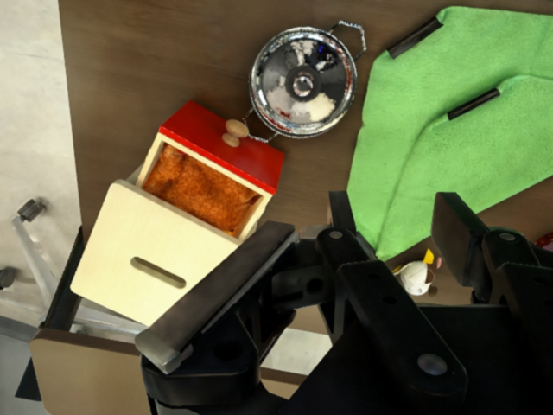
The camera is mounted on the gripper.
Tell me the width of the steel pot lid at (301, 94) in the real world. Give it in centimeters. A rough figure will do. ~10 centimeters
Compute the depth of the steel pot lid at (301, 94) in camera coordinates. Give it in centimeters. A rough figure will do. ~36 centimeters
